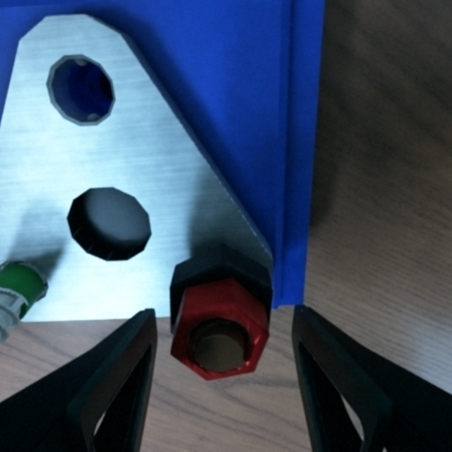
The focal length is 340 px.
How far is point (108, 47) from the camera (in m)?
0.11
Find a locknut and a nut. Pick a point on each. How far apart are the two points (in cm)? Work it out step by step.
Locknut: at (215, 298), depth ≈ 11.0 cm
Nut: at (220, 257), depth ≈ 12.2 cm
Difference across the image ≈ 1.2 cm
Depth difference = 12.2 - 11.0 = 1.2 cm
Straight-line distance = sqrt(difference across the image^2 + depth difference^2) = sqrt(1.2^2 + 1.2^2) = 1.7 cm
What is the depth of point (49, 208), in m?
0.14
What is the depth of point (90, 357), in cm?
8.3
